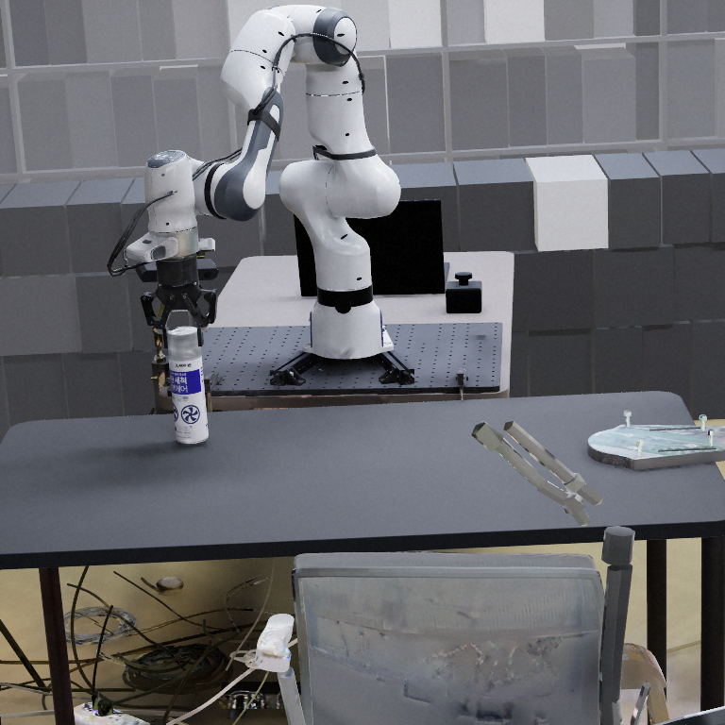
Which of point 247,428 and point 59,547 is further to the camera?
point 247,428

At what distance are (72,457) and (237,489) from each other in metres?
0.378

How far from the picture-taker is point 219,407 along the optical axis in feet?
12.289

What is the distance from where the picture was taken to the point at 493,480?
3243 millimetres

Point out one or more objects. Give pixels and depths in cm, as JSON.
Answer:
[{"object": "board", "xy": [639, 452], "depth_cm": 325.5}, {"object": "emergency stop box", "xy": [472, 303], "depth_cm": 425.1}, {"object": "spray can", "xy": [190, 424], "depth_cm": 347.4}]

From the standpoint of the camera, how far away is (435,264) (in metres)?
4.400

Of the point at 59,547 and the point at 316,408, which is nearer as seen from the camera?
the point at 59,547

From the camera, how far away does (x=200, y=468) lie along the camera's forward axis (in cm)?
337.3

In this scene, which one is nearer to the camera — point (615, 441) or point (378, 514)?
point (378, 514)

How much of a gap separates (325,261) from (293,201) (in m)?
0.134

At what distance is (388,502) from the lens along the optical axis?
316.5cm

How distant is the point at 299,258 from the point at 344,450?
3.530 ft

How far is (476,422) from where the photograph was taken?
3542mm

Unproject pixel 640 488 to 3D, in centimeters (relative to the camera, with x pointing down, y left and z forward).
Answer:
(21.0, -46.4, 316.9)

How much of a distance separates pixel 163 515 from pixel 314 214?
2.755 feet

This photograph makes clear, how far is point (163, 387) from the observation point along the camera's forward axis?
3.817 metres

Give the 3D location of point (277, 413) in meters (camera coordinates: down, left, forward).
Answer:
(0.097, 0.164, 3.657)

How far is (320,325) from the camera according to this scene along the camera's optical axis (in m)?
3.812
